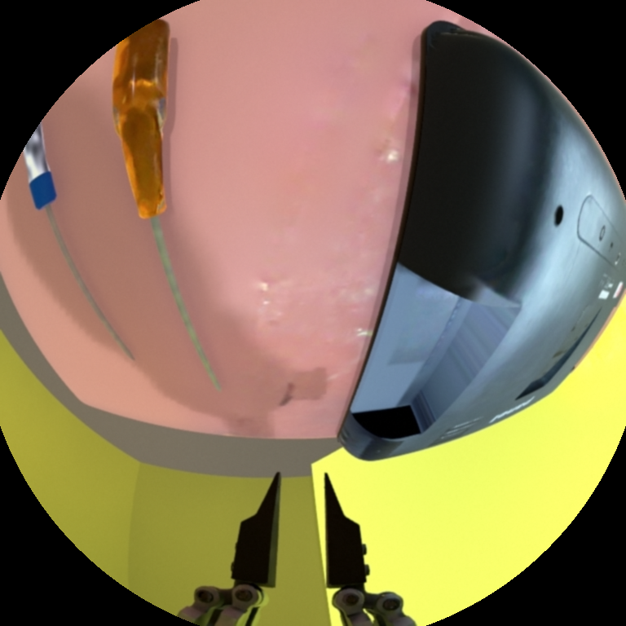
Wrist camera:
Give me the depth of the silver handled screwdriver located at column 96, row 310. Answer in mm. 102 mm
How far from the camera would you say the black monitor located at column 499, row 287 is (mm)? 70 mm
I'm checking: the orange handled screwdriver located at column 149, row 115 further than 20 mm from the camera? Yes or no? Yes
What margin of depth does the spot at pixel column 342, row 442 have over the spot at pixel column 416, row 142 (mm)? 148 mm
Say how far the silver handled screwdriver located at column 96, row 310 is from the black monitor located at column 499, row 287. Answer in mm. 218 mm
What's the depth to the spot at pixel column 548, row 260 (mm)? 62 mm
